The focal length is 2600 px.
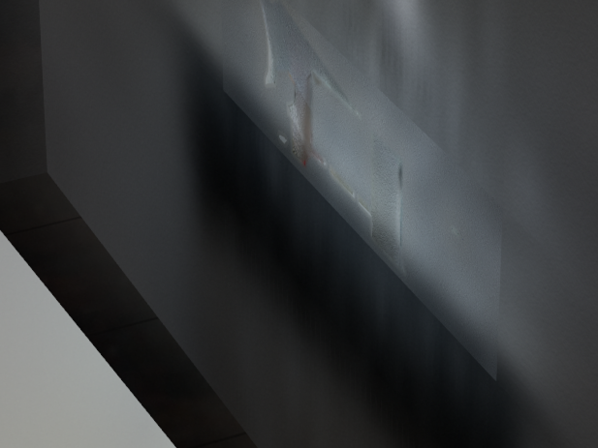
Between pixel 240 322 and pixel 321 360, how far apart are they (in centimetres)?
37.7

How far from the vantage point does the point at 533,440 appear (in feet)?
12.431

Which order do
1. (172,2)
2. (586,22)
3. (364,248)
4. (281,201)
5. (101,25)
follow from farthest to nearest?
(101,25), (172,2), (281,201), (364,248), (586,22)

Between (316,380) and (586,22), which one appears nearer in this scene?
(586,22)

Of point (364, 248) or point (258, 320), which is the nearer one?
point (364, 248)

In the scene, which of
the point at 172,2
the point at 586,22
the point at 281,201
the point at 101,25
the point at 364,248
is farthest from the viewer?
the point at 101,25

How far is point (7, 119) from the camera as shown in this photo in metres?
5.731

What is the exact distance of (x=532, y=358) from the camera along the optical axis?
3732 millimetres

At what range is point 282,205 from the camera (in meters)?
4.531

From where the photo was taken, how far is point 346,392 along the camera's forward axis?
4.435 m

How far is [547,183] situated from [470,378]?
19.11 inches

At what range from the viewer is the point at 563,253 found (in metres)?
3.568

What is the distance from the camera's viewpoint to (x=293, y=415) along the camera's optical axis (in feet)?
15.418

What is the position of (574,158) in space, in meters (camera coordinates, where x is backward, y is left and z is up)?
(-3.481, -0.369, 0.088)

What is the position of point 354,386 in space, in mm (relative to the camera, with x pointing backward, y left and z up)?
(-4396, -93, -275)

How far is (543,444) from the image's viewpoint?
3.762 m

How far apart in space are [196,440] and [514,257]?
1.367m

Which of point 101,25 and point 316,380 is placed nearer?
point 316,380

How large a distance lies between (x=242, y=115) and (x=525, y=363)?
1042 mm

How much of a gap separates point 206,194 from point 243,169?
22.8 centimetres

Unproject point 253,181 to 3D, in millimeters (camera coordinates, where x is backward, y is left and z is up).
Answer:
(-4640, 81, 76)

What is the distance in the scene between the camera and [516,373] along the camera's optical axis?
12.451ft

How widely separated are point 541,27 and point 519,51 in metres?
0.084
